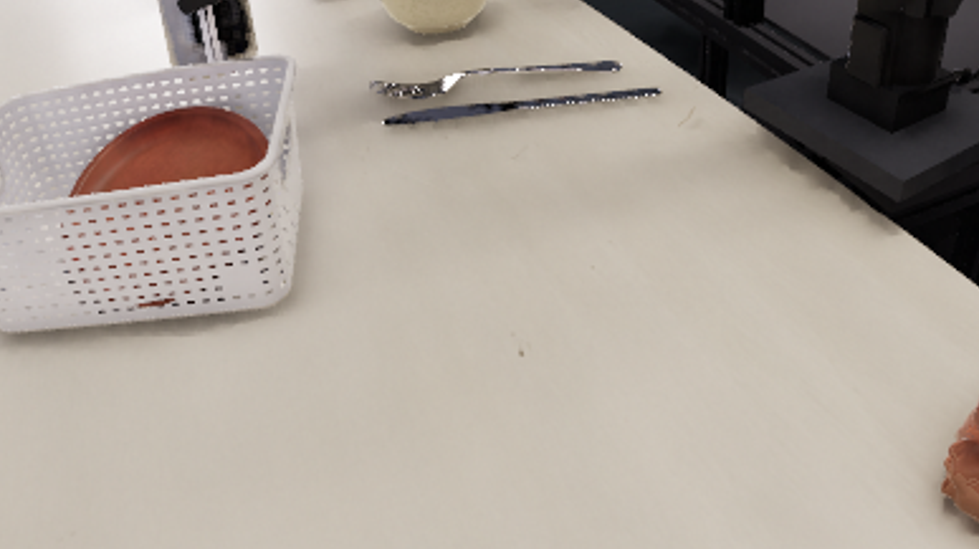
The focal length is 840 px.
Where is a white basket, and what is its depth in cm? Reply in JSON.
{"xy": [256, 282], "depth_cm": 42.5}
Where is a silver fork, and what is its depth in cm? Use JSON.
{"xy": [431, 92], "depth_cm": 64.8}
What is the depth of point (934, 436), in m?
0.351
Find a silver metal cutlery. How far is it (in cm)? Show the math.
Location: (428, 112)
Edge pixels: (384, 120), (659, 90)
Span in pixels = sqrt((659 - 384)^2 + (120 - 90)^2) = 277 px
Physical span: about 20.8 cm
Distance from the camera = focal length * physical span / span in pixels = 840 * 20.8 / 277 = 63.1 cm
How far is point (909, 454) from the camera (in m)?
0.344
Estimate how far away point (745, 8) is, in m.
0.806
